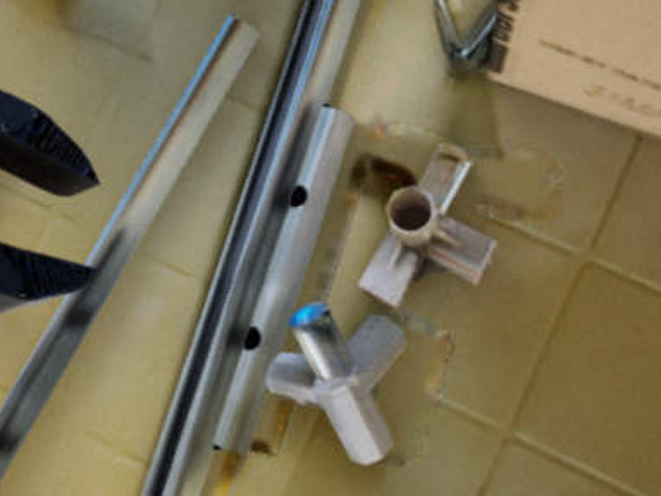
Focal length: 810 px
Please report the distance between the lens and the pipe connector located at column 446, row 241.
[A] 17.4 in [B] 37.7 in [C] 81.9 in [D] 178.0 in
A
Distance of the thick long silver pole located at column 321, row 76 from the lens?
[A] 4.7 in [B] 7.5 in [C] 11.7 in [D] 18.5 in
D
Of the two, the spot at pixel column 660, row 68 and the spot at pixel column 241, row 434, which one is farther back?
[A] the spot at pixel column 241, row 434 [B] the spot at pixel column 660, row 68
A
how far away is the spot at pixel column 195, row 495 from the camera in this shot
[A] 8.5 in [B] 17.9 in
B
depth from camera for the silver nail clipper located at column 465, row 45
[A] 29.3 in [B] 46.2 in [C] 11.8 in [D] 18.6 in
D
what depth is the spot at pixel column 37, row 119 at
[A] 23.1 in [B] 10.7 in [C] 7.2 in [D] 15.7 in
D
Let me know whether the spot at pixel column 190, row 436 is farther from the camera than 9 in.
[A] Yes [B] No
A
